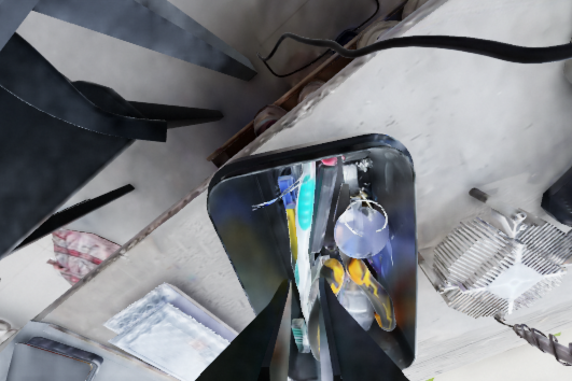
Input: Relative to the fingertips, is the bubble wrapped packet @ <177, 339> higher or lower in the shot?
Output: lower
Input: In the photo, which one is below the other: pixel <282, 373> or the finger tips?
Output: pixel <282, 373>
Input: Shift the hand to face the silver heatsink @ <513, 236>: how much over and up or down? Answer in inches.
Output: right 5.5 inches, up 1.5 inches
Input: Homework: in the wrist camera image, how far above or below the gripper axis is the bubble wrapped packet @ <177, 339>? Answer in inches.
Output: down 2.9 inches
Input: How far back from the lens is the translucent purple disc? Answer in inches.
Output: about 5.8 inches
